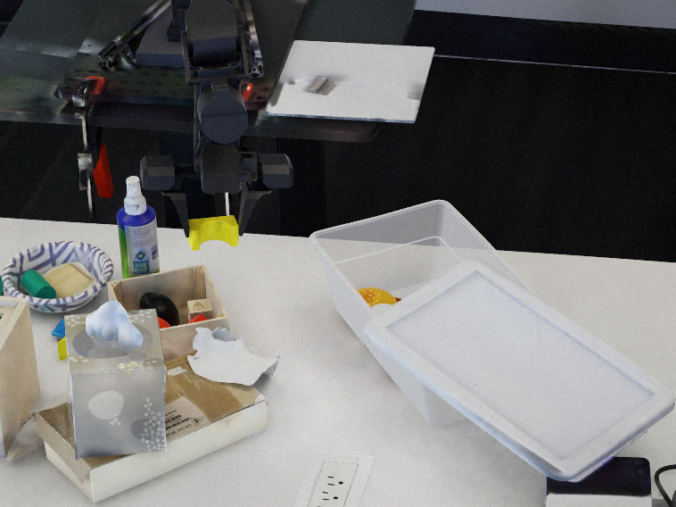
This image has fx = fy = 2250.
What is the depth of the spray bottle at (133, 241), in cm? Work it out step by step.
Actual span ≈ 5.0 cm
Opposite edges: (119, 243), (157, 239)
Span in pixels = √((157 − 119)² + (243 − 239)²) = 38 px
Distance from the camera = focal length × actual span ÷ span in pixels = 2250 × 5.0 ÷ 38 = 296.1 cm
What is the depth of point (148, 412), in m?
2.620
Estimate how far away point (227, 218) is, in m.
2.848
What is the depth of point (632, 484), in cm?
251.1
